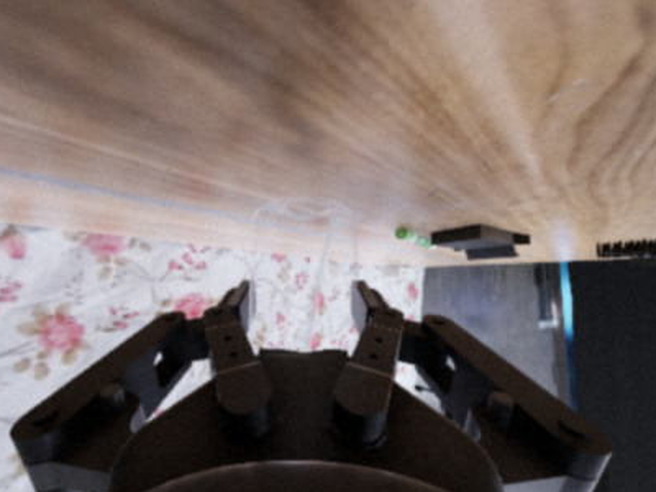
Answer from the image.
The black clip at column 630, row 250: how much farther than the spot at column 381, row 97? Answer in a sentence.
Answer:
It's 39.8 centimeters farther away.
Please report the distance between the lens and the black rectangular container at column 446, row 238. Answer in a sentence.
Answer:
I'd say 38.9 centimeters.
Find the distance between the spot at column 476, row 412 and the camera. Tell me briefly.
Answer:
About 7.4 centimeters.
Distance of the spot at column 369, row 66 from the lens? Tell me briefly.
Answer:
Looks like 10.3 centimeters.
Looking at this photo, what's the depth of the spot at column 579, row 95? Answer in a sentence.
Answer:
That's 12.9 centimeters.
